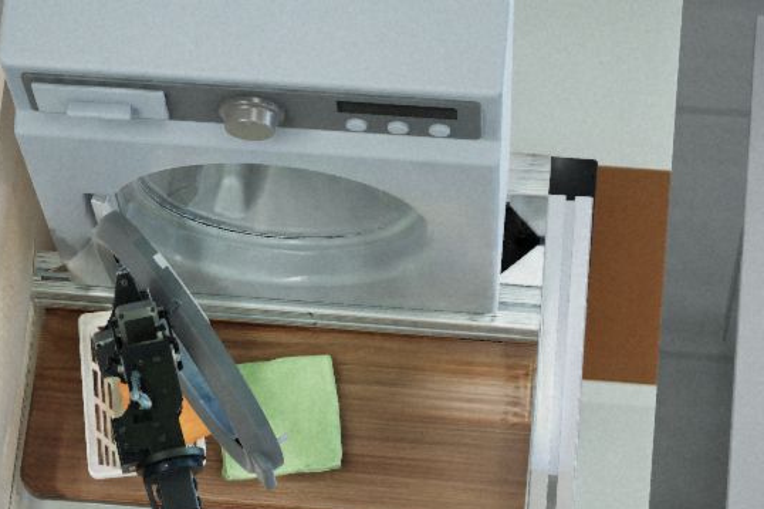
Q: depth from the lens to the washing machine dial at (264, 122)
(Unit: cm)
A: 244
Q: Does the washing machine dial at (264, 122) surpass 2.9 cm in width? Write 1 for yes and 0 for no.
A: 1
